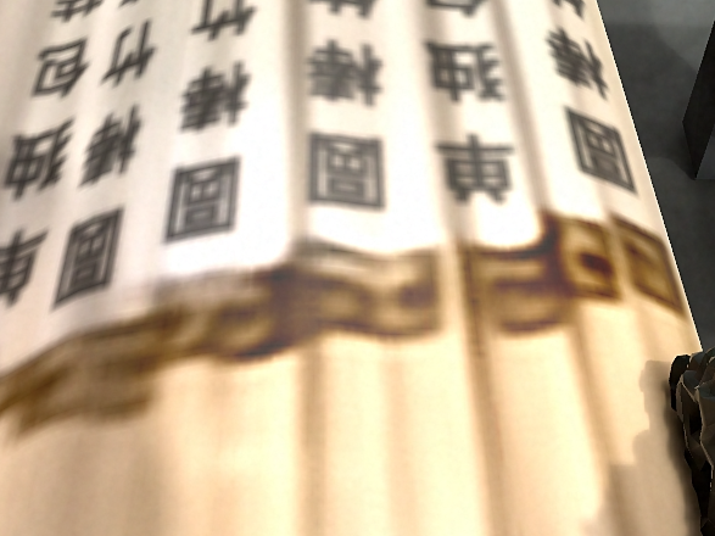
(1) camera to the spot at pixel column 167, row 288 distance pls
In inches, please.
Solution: 3.6
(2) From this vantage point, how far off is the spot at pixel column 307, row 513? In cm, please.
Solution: 7.7
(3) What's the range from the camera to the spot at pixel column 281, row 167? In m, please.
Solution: 0.100
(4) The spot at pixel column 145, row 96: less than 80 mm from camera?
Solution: no
